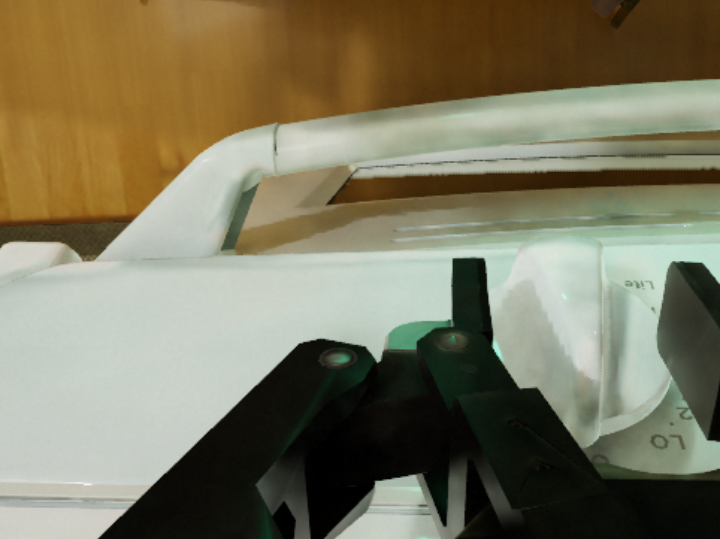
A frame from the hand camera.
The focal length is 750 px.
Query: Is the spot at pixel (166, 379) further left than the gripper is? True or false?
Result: True.
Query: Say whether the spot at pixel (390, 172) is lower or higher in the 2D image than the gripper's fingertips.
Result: Higher.
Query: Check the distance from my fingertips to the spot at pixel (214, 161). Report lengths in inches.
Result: 5.9
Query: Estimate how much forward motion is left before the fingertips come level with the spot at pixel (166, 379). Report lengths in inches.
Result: 0.4
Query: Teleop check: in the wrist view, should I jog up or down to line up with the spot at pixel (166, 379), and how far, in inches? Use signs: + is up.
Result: -1.2
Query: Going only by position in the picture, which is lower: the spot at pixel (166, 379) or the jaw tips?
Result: The spot at pixel (166, 379).
